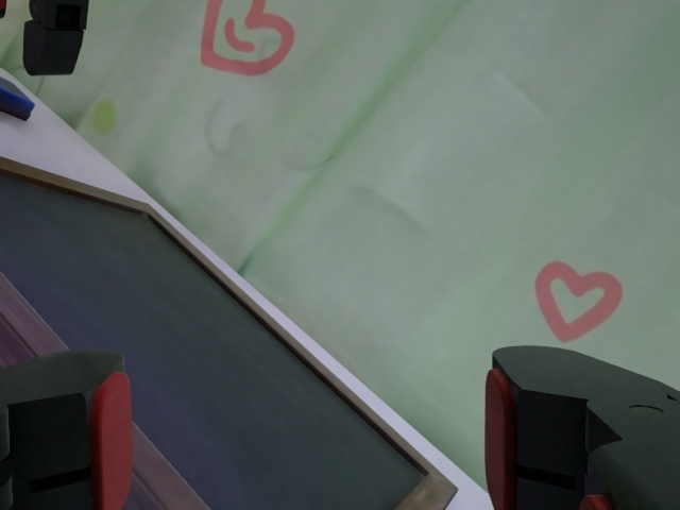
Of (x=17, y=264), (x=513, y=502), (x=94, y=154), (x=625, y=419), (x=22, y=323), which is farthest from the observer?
(x=94, y=154)

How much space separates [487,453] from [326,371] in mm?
373

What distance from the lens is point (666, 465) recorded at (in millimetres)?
91

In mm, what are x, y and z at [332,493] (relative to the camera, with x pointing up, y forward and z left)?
(-138, 353, 5)

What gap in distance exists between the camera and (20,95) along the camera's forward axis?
0.648 m

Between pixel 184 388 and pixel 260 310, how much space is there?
0.708 feet

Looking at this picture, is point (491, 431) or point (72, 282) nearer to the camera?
point (491, 431)

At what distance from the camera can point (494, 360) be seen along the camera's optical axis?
0.548 feet

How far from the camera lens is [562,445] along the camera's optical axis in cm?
13.2

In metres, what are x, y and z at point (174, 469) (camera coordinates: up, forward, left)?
(-0.093, 0.266, 0.072)

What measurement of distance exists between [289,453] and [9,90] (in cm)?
50.2

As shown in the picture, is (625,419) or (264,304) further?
(264,304)

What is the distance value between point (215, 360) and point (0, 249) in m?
0.145

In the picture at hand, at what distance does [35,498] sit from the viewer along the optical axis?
0.132 metres

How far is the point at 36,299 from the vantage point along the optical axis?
324 millimetres

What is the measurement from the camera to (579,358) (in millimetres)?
165

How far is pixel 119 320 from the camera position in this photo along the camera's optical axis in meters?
0.367

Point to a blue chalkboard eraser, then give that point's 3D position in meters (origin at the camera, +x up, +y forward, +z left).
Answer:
(10, 104), at (0.156, 0.632, 0.341)
